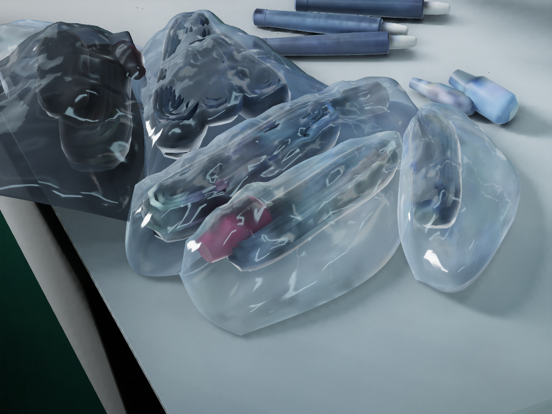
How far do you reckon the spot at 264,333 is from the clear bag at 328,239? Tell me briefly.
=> Around 2.7 inches.
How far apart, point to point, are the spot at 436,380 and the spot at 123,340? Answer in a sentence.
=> My estimate is 8.9 inches.
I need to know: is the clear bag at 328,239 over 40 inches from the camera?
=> No.
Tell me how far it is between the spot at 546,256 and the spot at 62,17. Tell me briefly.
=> Just about 17.3 inches.
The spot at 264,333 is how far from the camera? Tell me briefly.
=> Somewhere near 19.2 inches.
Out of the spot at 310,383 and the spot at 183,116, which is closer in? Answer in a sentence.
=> The spot at 310,383 is closest.
